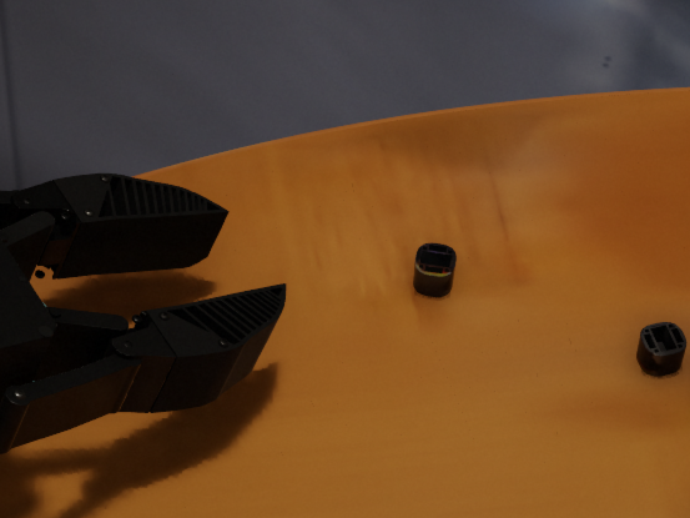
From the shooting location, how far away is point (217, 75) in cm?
206.4

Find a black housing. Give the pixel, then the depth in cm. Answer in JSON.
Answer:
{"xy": [428, 275], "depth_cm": 94.5}

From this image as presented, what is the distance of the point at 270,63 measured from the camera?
81.70 inches

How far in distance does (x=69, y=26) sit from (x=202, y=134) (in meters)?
0.160

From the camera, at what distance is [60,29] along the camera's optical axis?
208.9 cm

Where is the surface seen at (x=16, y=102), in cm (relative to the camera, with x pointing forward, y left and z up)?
(203.4, 25.8, 12.3)

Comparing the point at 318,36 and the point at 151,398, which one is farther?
the point at 318,36

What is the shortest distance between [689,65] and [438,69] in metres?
0.202

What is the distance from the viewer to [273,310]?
88.5cm

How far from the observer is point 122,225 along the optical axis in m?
0.896

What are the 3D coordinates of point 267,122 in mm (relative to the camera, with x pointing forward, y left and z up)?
(2033, 61, 107)

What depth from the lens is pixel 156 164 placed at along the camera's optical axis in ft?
6.558

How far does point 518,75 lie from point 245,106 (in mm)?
221

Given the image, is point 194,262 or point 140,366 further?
point 194,262

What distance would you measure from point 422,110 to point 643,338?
3.703 feet

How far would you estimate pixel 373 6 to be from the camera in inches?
83.55

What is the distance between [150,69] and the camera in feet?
6.774

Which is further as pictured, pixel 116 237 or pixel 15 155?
pixel 15 155
